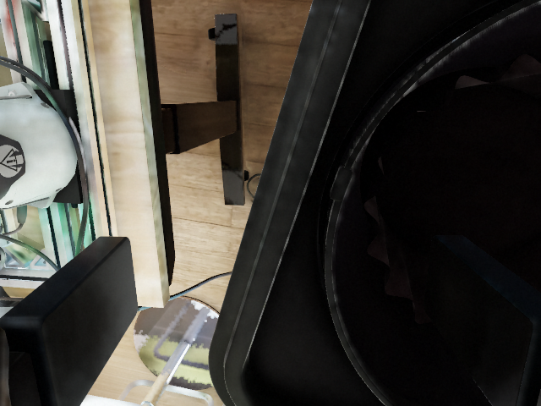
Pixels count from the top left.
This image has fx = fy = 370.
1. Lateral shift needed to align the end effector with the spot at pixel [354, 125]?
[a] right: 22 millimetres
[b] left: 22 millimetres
a
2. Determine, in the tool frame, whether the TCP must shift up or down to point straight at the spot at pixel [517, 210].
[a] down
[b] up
a
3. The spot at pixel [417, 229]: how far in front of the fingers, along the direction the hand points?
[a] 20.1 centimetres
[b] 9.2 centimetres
b
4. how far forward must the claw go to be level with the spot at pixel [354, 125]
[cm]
2.1 centimetres
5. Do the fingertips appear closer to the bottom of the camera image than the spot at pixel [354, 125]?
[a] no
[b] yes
b
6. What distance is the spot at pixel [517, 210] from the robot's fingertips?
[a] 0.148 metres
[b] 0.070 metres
a
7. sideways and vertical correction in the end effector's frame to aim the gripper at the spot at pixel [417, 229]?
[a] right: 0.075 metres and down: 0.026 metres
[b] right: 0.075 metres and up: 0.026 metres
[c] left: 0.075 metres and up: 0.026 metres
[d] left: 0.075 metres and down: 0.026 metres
a
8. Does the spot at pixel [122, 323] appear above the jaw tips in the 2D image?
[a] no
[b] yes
a
